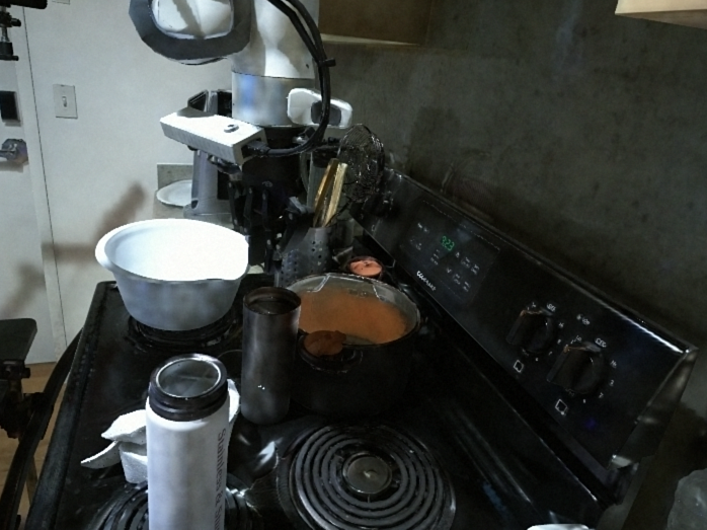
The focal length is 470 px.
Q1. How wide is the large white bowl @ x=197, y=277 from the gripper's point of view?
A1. 0.219 m

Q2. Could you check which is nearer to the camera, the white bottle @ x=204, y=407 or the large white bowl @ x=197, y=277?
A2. The white bottle

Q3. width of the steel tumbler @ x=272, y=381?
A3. 0.072 m

